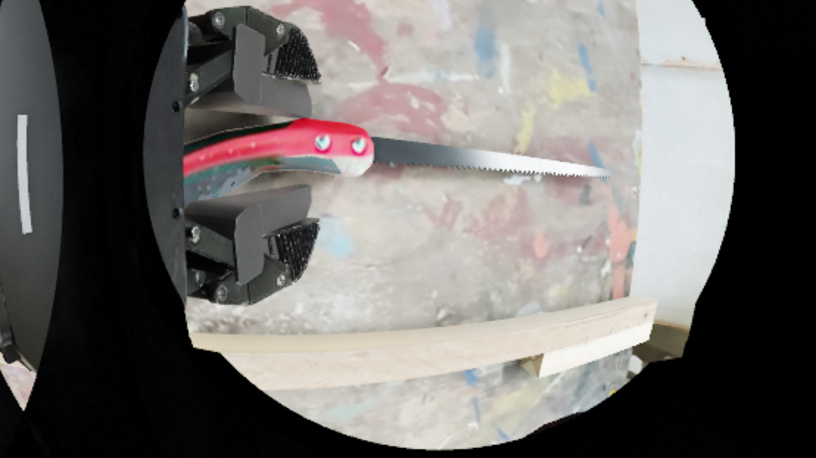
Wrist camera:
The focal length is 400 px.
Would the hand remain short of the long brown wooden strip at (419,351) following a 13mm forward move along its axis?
yes
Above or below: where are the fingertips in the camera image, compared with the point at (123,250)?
The fingertips appear above the point at (123,250) in the camera image.
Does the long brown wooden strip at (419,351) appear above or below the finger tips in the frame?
The long brown wooden strip at (419,351) appears below the finger tips in the frame.
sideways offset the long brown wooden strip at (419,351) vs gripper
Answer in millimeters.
I'd say 56mm right.
